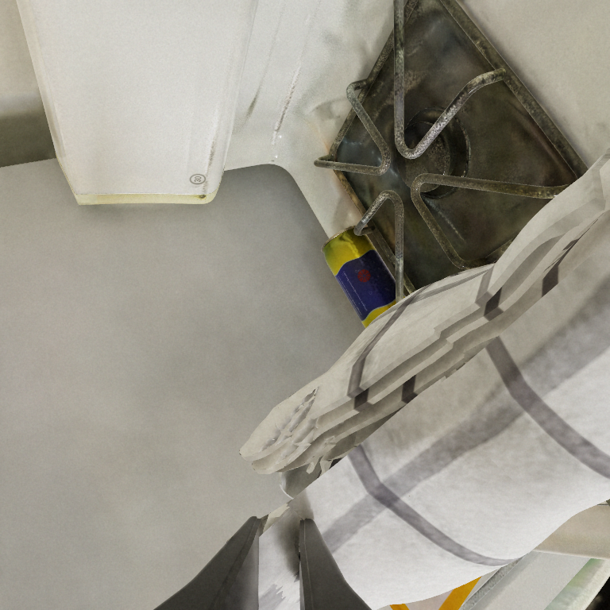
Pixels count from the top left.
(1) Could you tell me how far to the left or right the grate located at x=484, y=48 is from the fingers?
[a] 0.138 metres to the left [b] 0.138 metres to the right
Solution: [b]
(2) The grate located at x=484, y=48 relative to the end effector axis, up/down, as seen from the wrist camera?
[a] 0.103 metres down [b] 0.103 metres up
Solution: [b]
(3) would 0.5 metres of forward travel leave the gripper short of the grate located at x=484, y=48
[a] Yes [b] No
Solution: [b]
